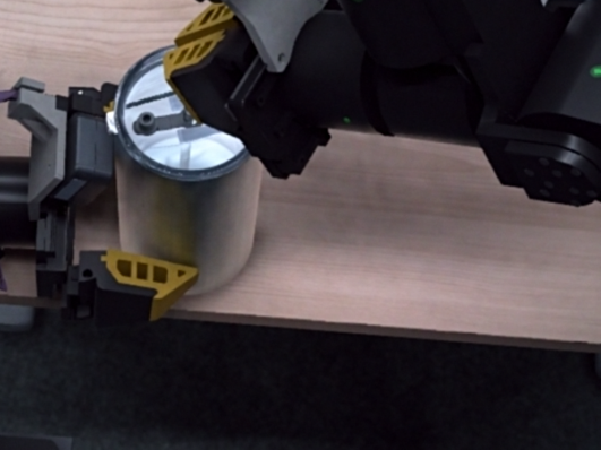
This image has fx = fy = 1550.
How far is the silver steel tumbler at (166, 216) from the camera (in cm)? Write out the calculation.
True size ≈ 8.6 cm
Opposite edges: (117, 209), (254, 230)
Size in pixels = sqrt((254 - 117)^2 + (230 - 209)^2) = 139 px
Depth = focal length * true size / size in pixels = 1550 * 8.6 / 139 = 95.9 cm
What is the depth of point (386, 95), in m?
0.698
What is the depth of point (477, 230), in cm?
101.8
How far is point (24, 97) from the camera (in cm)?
88.0
